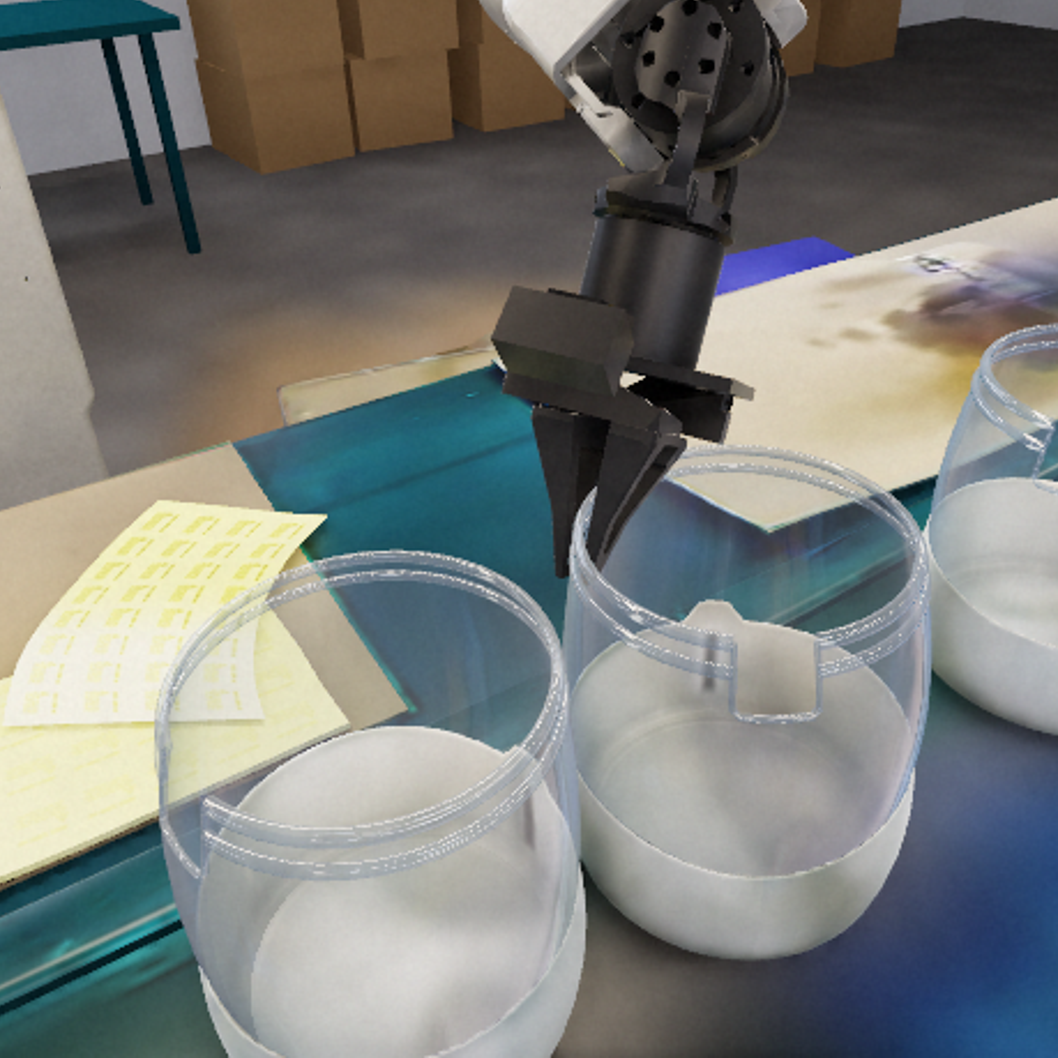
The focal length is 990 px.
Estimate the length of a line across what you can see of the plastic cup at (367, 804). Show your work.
Real size ≈ 16.6 cm
Opposite edges: (159, 804), (580, 804)
Size in pixels = 580 - 159 = 421 px
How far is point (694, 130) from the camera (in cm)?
37.6
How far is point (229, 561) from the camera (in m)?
0.694
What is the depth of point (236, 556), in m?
0.699
